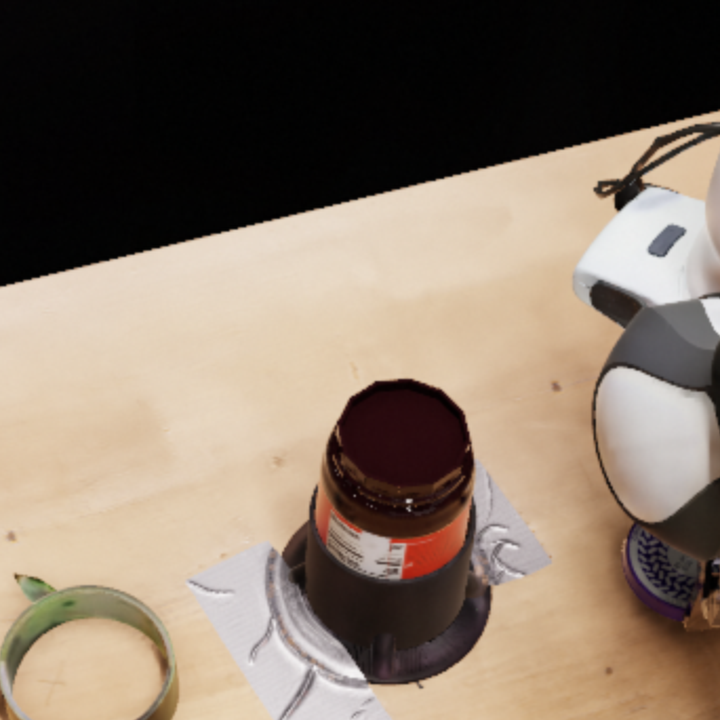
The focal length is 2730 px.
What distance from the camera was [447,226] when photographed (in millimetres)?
1473

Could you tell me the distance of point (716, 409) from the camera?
975 millimetres

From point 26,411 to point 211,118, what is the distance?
50.5 centimetres

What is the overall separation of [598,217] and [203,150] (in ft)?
1.493

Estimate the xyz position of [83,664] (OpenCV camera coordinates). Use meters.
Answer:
(-0.131, 0.144, 1.295)

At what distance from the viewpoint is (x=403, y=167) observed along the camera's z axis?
192.1 cm

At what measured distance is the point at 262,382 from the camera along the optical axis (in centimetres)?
140.1

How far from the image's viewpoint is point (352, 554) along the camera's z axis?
4.106ft

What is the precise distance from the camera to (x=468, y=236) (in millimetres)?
1470

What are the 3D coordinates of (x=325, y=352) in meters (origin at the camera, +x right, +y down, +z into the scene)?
(-0.018, -0.004, 1.416)

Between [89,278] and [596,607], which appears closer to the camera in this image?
[596,607]

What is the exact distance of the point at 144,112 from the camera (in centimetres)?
183.1

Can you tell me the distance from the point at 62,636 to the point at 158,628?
0.052 metres

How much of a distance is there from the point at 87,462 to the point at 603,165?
13.60 inches

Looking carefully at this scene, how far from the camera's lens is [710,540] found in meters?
1.022

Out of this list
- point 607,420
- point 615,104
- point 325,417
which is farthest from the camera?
point 615,104

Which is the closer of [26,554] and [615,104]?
[26,554]
